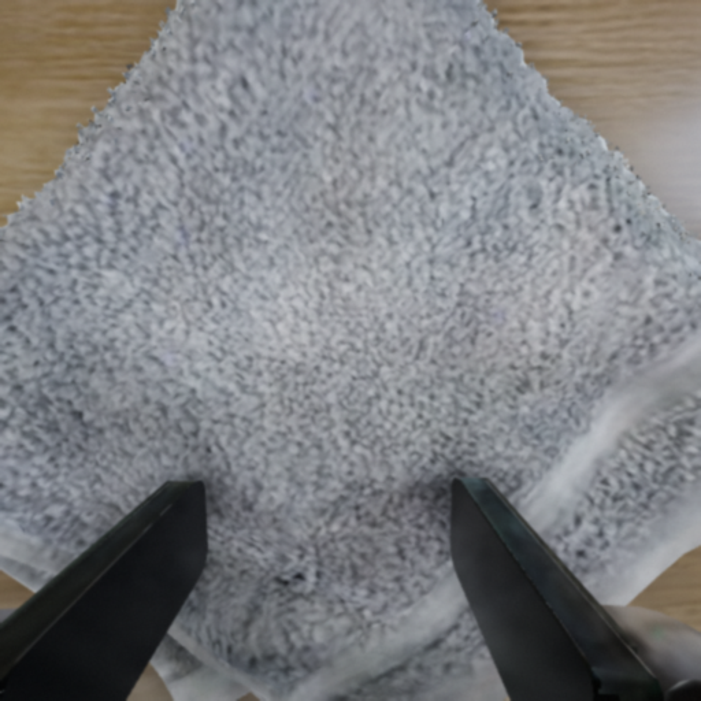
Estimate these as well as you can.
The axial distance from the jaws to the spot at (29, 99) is 25 millimeters.
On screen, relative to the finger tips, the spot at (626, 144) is higher.
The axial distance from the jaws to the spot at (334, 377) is 7 millimeters.
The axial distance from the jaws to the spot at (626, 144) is 25 millimeters.
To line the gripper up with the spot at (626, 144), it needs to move 86 millimeters to the right.
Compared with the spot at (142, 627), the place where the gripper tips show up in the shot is higher.
